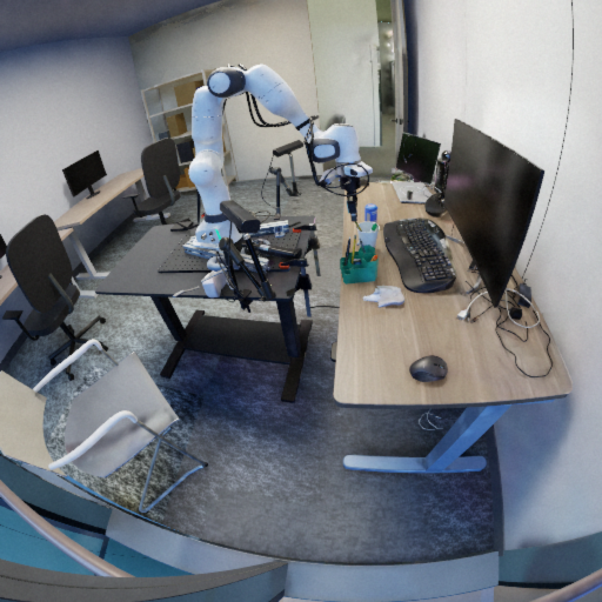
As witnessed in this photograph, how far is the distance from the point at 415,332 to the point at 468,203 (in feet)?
1.761

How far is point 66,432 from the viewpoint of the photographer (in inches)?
37.26

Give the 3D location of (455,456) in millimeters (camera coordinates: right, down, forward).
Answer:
(604, 608, 926)

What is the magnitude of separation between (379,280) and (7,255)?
6.241ft

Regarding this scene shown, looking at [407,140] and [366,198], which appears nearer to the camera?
[366,198]

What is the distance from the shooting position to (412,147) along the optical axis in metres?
1.893

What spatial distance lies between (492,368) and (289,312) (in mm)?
944

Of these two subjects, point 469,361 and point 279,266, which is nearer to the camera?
point 469,361

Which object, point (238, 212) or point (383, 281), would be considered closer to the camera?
point (238, 212)

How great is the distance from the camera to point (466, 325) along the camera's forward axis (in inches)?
32.11

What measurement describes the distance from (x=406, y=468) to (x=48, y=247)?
2.365 m

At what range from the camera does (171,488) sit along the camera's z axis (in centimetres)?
114.1

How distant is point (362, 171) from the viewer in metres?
0.876

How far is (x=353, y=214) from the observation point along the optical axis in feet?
3.336

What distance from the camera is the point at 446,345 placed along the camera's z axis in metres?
0.773

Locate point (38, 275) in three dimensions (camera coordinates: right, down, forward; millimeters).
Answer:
(-1617, -156, 1294)

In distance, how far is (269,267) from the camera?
1.086m

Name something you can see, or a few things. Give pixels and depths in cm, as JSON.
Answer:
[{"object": "black keyboard", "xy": [414, 256], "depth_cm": 103.4}, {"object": "black monitor", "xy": [479, 168], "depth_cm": 79.2}, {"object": "grey laptop", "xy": [420, 195], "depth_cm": 148.5}, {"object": "green hexagonal pen holder", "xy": [353, 271], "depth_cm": 97.6}, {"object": "black computer mouse", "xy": [434, 373], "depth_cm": 67.7}, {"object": "grey cloth", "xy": [398, 298], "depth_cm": 90.7}]
